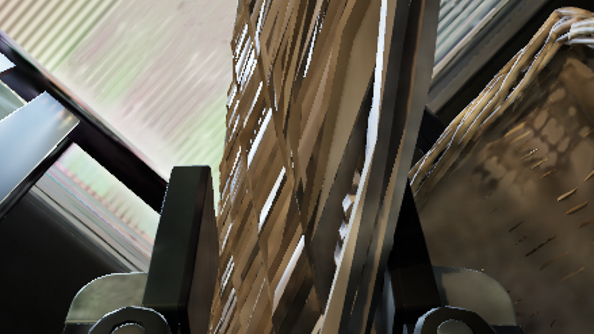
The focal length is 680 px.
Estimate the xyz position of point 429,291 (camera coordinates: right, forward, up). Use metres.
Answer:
(0.020, 0.105, -0.019)

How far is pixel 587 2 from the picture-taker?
5.645 feet

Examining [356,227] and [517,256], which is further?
[517,256]

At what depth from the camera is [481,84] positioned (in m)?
1.747

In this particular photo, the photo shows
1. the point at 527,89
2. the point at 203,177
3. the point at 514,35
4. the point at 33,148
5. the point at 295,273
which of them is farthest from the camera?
the point at 514,35

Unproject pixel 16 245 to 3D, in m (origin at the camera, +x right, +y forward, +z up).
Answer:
(-0.707, 1.723, -0.198)

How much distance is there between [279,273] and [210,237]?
40 millimetres

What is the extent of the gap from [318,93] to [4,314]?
1.849 metres

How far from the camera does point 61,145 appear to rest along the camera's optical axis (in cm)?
159.4

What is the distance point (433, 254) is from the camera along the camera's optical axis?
0.530 metres

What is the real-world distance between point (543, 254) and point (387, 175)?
0.468 m

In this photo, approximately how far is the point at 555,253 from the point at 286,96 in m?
0.421

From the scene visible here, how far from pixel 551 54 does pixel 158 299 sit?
434mm

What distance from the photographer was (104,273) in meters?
1.770

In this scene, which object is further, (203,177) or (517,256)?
(517,256)

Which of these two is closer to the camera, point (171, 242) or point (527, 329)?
point (171, 242)

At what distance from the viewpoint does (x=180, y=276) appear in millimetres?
107

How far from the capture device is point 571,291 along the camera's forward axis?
544 millimetres

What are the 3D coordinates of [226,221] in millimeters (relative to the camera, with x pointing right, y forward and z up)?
(-39, 375, -30)

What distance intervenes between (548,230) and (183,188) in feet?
1.492

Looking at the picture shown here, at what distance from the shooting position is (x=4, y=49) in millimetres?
1508

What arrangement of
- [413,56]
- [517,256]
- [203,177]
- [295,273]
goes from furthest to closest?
[517,256] → [295,273] → [203,177] → [413,56]

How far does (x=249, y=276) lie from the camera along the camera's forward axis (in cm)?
23.2
